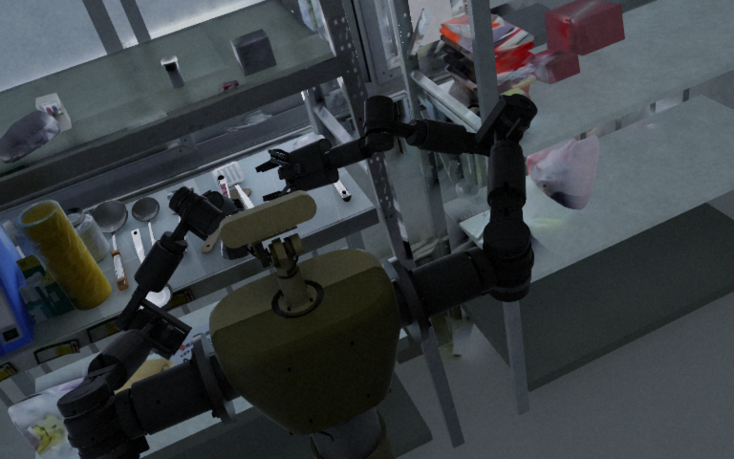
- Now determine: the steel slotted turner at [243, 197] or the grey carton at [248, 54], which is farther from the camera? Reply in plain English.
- Looks like the steel slotted turner.
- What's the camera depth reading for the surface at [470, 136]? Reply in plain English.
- Somewhere near 4.9 ft.
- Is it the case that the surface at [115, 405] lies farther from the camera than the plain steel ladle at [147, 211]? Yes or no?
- no
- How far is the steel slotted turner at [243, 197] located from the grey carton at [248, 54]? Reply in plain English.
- Approximately 1.6 ft.
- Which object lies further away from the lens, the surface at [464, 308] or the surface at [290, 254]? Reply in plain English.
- It's the surface at [464, 308].
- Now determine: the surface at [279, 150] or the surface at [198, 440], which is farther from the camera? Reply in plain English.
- the surface at [198, 440]
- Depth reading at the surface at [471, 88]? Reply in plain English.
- That's 6.7 ft.
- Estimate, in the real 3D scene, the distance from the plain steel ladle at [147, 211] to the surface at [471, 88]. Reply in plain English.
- Approximately 3.3 ft.
